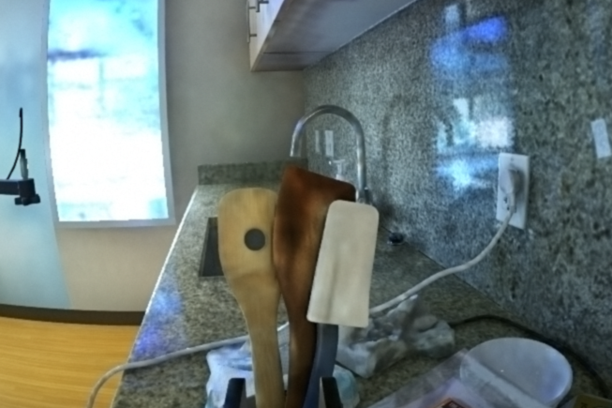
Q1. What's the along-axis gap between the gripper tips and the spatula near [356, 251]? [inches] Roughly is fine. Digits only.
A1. 5

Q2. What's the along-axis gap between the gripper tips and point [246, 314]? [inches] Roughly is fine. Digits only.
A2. 4

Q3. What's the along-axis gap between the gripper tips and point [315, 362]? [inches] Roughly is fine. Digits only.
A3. 3

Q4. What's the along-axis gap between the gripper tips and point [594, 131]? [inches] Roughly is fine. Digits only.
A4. 7

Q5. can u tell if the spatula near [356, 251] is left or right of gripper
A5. right

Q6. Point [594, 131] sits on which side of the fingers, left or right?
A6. right

